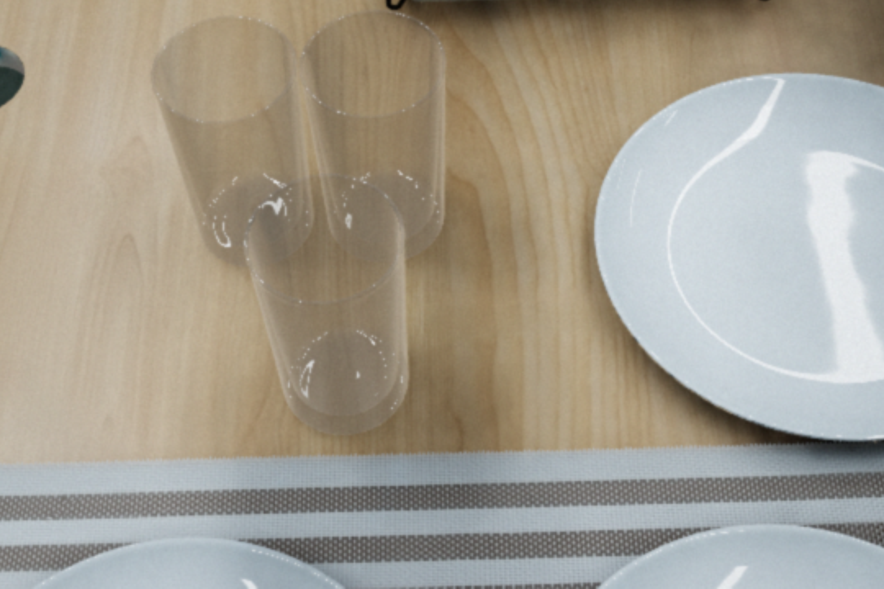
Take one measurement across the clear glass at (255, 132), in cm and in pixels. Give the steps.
Real size ≈ 5.7 cm
Opposite edges: (176, 158), (302, 118)
Apparent size = √((302 − 176)² + (158 − 118)²) = 132 px
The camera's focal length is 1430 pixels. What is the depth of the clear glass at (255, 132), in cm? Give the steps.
Depth = focal length × real size / apparent size = 1430 × 5.7 / 132 = 61.8 cm
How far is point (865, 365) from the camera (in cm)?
61.9
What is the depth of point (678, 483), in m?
0.595
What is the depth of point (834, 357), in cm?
62.2
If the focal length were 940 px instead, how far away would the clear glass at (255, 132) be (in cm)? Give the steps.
Depth = focal length × real size / apparent size = 940 × 5.7 / 132 = 40.6 cm
